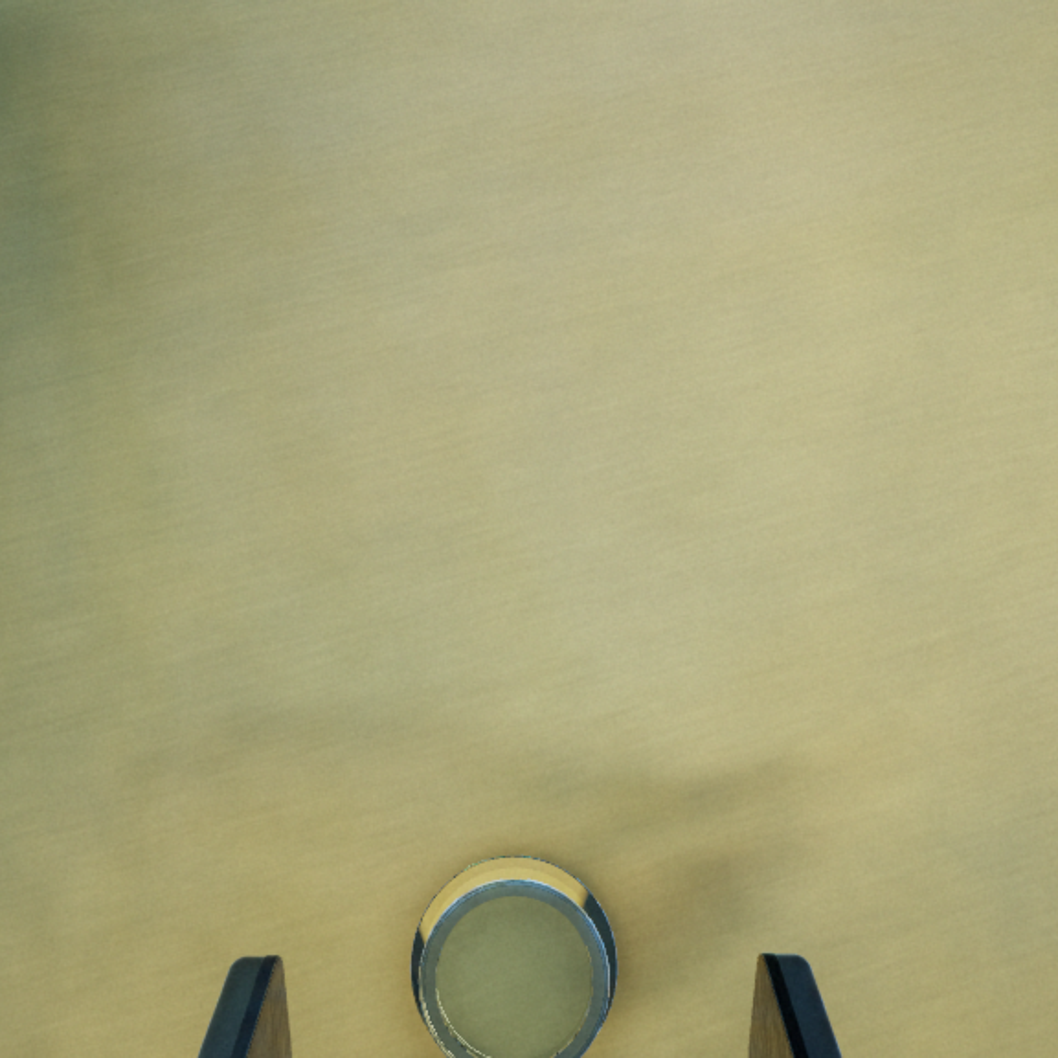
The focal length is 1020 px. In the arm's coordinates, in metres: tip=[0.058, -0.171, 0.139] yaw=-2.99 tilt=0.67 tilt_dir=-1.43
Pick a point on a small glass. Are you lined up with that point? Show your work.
Small glass: at (495, 922)
Spot straight below the gripper: (515, 947)
Error right in the image ~ -0.004 m
Error up in the image ~ 0.005 m
Image right, in the arm's axes = (cos(yaw), sin(yaw)) = (cos(-2.99), sin(-2.99)) = (-0.989, -0.151)
Image up, in the arm's axes = (-sin(yaw), cos(yaw)) = (0.151, -0.989)
Move = error right * image right + error up * image up = -0.004 * (-0.989, -0.151) + 0.005 * (0.151, -0.989) = (0.005, -0.004) m
New position = tip + move = (0.058, -0.171) + (0.005, -0.004) = (0.063, -0.175) m
Length of the move = sqrt(0.005**2 + (-0.004)**2) = 0.006 m
Lined up (within 0.02 m)? 0.006 < 0.02, so yes
